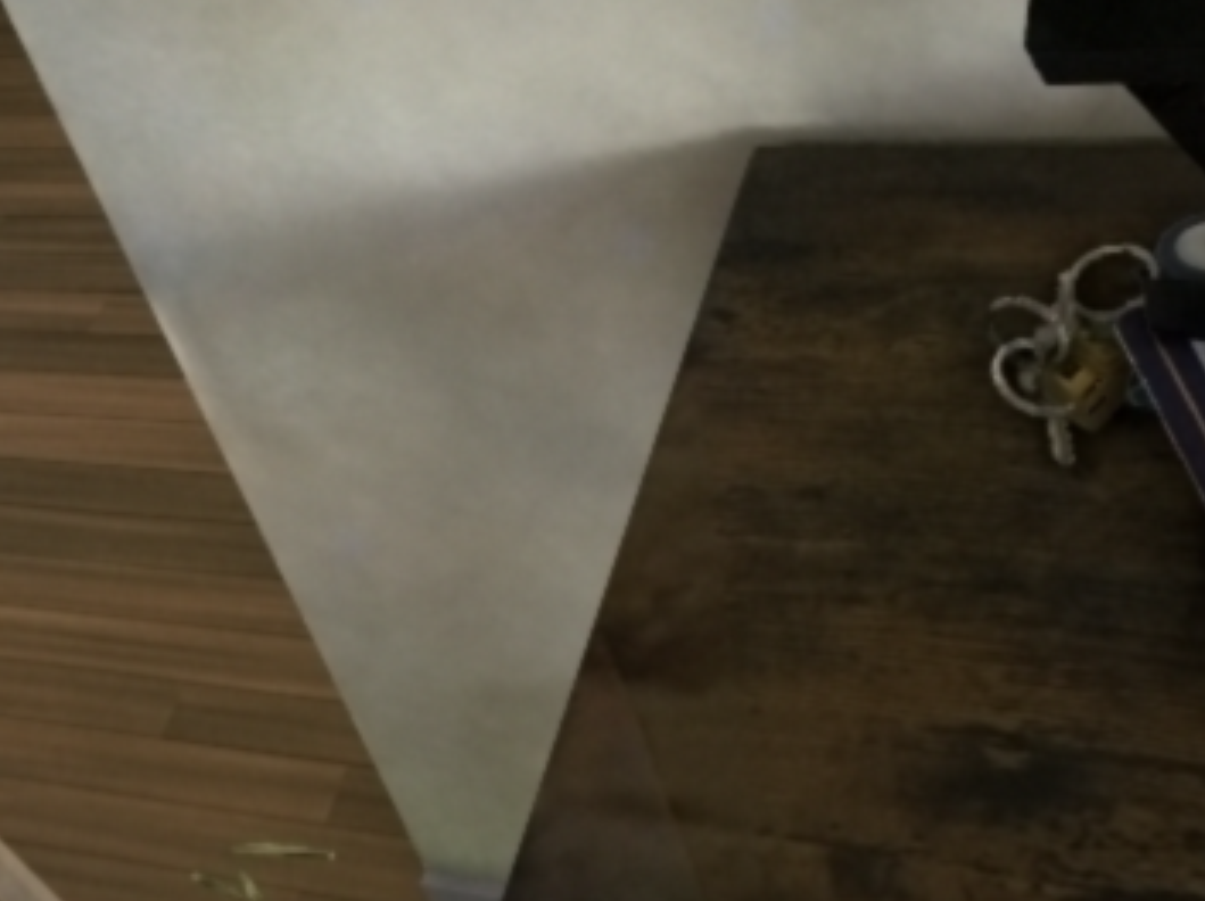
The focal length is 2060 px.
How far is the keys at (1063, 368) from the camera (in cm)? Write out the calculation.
True size ~ 5.0 cm
Edge pixels: (1006, 297), (1105, 421)
Size in pixels = sqrt((1105 - 1006)**2 + (421 - 297)**2) = 159 px
Depth = focal length * true size / size in pixels = 2060 * 5.0 / 159 = 64.8 cm
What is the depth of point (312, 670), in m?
1.683
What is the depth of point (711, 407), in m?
0.703
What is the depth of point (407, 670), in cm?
119.2
